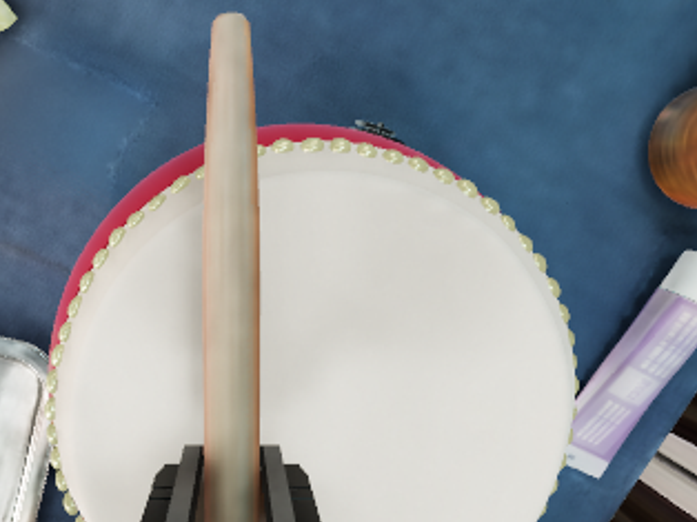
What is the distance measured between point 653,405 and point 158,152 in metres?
0.37

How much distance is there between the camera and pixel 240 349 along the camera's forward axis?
0.11 metres

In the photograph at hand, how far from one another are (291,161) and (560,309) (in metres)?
0.12

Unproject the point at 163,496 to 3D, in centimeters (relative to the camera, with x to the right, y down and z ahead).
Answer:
(-5.0, 6.0, 10.9)

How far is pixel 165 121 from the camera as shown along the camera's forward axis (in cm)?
24.1

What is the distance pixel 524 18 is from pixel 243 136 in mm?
267

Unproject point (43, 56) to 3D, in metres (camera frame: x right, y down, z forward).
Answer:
(-0.187, -0.125, 0.212)

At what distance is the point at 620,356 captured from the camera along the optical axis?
0.34 meters

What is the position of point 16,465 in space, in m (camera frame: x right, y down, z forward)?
(-0.220, 0.134, 0.247)

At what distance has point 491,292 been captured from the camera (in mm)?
178

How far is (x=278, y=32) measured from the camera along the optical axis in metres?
0.25

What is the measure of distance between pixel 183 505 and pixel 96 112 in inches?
8.98

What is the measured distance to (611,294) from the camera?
0.35 m

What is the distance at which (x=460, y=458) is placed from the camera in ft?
0.61

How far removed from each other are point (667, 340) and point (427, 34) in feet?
0.78

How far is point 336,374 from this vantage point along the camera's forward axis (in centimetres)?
16.6

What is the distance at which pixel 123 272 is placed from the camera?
5.40 inches
